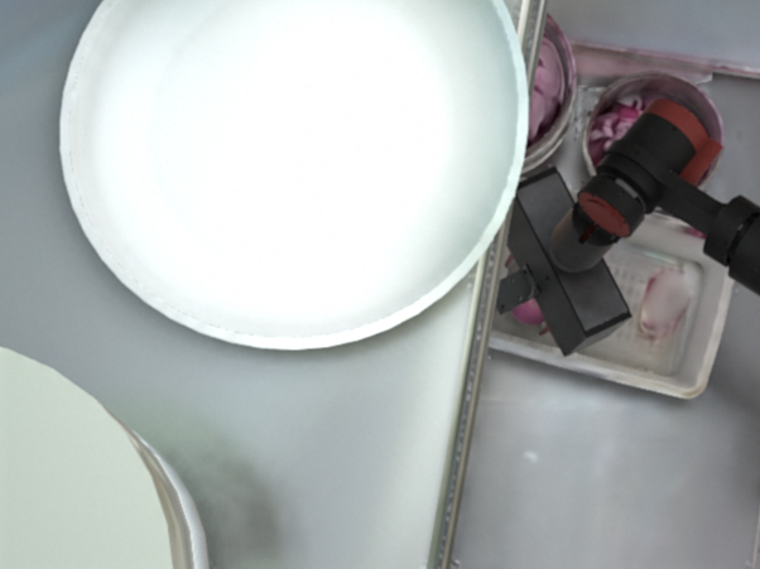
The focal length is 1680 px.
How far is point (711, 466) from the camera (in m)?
1.525
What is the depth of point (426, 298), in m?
0.776
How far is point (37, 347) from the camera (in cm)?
80.4
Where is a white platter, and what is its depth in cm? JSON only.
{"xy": [269, 68], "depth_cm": 82.2}
